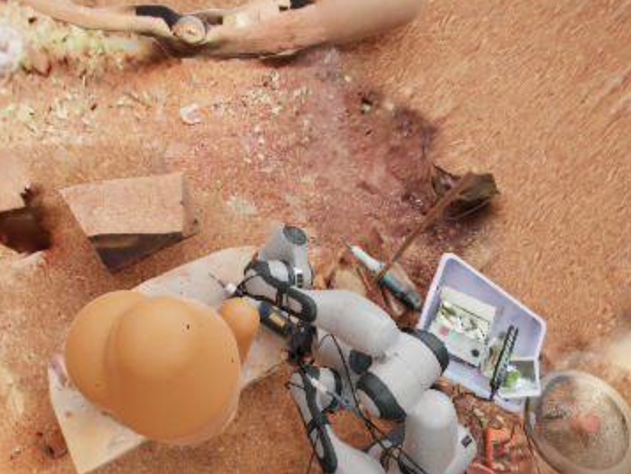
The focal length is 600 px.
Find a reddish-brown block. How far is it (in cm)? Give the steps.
Pixel: (110, 223)
Opposite edges: (83, 232), (190, 196)
Apparent size = sqrt((190 - 83)^2 + (232 - 196)^2) = 113 px
Actual size ≈ 37.4 cm
Distance = focal length * actual size / apparent size = 600 * 37.4 / 113 = 198.6 cm
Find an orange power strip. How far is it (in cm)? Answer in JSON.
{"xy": [502, 441], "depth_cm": 198.4}
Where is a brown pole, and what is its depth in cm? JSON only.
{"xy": [398, 253], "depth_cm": 179.7}
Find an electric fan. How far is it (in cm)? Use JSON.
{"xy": [566, 428], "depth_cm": 193.8}
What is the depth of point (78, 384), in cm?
99.1
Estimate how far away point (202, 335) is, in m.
0.915
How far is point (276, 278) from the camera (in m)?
1.452
